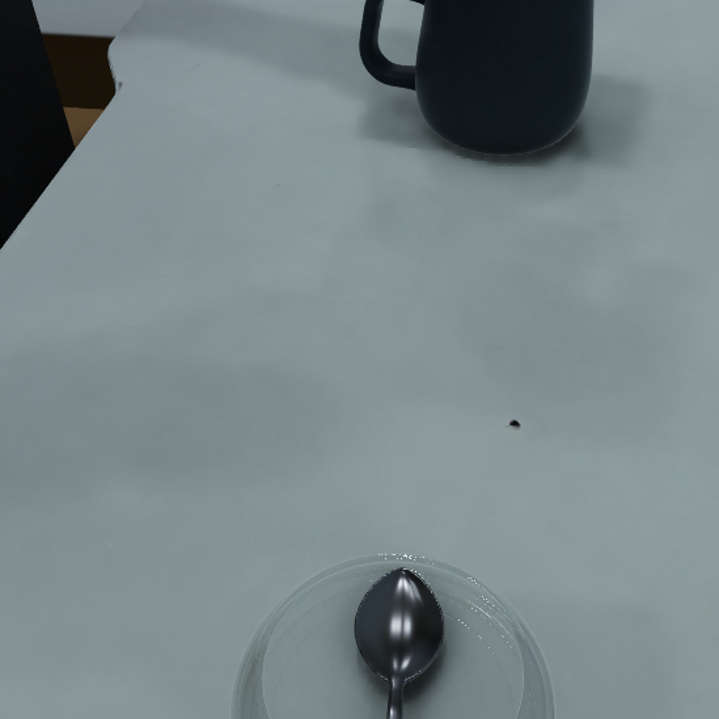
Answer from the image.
The camera depth at the spot at 126,76 is 21.9 in.
The depth of the spot at 625,482 is 12.1 in.
Along the camera's viewing axis, the spot at 504,47 is 17.1 in out.
The actual distance between the spoon near 393,648 and the cup near 507,37 is close to 12.1 in.
The estimated depth of the cup near 507,37 from the camera is 17.0 in.
The depth of the spoon near 393,648 is 10.0 in.
